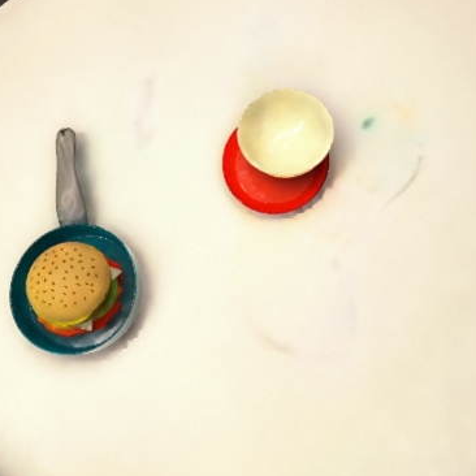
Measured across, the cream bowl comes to 0.079 metres.
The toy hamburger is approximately 0.079 metres in width.
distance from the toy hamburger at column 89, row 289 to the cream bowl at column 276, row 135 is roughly 0.212 metres
